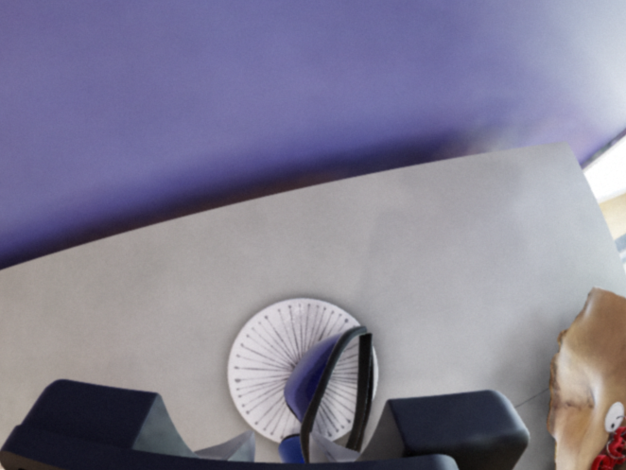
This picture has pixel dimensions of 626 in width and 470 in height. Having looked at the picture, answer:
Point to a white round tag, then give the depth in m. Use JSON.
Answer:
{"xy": [616, 415], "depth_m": 0.231}

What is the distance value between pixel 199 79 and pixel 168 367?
0.630 ft

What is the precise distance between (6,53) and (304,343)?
0.248m

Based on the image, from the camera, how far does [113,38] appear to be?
0.468 ft

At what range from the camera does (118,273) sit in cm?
25.9

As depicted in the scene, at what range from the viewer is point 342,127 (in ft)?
0.942

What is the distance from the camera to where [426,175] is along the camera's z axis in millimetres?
310

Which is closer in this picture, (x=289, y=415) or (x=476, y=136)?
(x=289, y=415)

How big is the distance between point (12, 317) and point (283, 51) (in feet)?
0.972

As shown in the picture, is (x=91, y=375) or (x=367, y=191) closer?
(x=91, y=375)

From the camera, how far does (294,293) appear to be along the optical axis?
0.266m

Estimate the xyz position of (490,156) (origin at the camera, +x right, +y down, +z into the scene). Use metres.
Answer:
(0.170, -0.077, 0.325)

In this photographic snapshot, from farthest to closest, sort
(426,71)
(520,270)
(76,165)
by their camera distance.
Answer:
(520,270)
(426,71)
(76,165)

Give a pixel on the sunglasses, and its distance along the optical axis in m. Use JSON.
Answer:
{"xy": [309, 374], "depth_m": 0.216}

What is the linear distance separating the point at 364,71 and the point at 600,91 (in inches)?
13.53

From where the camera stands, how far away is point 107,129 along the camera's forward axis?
198 millimetres

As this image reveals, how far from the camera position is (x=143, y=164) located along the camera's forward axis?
0.801 ft

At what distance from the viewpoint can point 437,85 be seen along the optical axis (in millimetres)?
266

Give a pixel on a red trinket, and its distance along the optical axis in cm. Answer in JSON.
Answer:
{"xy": [615, 455], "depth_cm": 21.9}

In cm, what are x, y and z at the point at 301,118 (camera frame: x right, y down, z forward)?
(-0.9, -8.4, 26.0)
